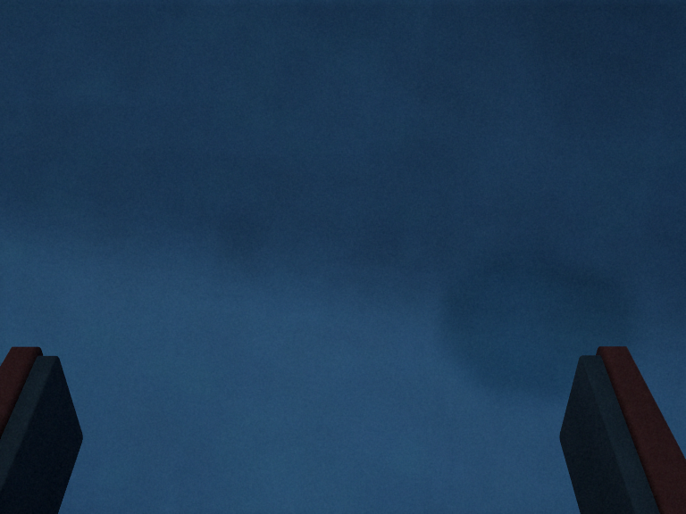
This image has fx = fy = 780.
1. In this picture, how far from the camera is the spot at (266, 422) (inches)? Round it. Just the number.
23
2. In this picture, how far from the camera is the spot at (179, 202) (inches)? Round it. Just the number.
24
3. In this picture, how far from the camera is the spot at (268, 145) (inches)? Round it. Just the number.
24
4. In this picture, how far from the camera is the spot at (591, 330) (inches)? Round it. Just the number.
23
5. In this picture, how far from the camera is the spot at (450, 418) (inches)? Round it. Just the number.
23
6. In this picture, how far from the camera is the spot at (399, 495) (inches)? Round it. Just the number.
22
